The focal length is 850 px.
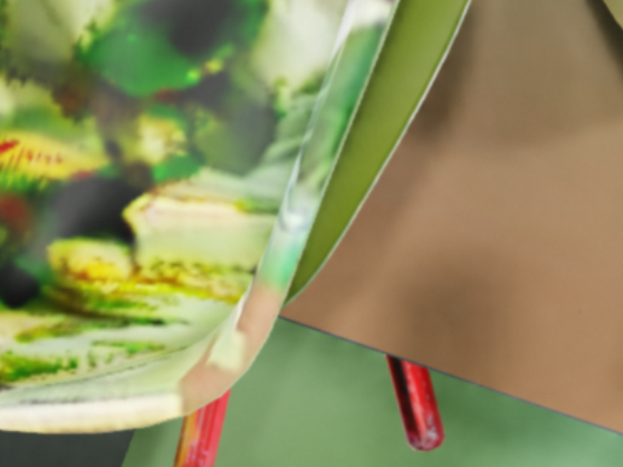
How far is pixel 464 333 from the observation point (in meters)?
0.23

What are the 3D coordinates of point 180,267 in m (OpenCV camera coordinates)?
(-0.020, 0.005, 0.130)

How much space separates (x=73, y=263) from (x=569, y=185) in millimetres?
134

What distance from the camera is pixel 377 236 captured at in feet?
0.71

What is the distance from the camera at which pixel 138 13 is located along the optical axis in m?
0.12

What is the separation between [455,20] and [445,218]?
0.09 metres

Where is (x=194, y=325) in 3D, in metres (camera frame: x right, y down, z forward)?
(-0.019, 0.015, 0.135)

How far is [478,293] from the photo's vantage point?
222 mm

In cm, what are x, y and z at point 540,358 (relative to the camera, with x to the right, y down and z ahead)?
(6.0, 3.3, 22.8)

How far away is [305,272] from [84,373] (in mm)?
40

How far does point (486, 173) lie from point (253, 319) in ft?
0.34

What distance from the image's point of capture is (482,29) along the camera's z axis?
0.20 meters

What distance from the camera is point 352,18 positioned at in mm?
119

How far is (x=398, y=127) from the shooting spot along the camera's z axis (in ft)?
0.43

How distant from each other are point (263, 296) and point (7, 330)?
0.130 feet

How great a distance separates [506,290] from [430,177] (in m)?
0.04

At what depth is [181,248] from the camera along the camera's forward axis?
12.9cm

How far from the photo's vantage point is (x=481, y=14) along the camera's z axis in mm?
202
